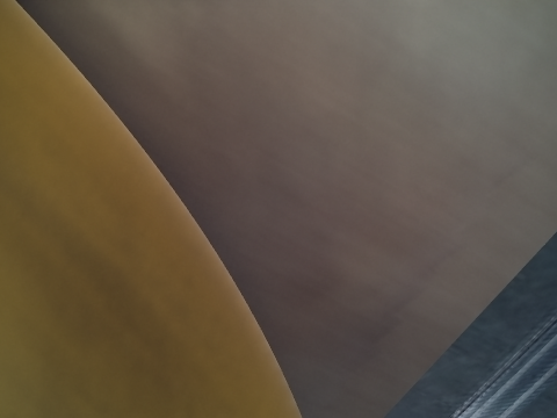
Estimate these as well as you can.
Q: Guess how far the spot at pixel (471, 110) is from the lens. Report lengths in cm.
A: 6.9 centimeters or so.
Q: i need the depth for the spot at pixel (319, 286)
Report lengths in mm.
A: It's about 79 millimeters away.
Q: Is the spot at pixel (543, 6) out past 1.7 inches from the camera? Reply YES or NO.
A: YES
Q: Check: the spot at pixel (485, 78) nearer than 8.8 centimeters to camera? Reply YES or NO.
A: YES
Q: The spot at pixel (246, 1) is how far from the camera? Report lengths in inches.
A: The depth is 2.4 inches.
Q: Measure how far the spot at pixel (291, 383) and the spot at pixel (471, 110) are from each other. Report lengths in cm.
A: Close to 4.9 centimeters.
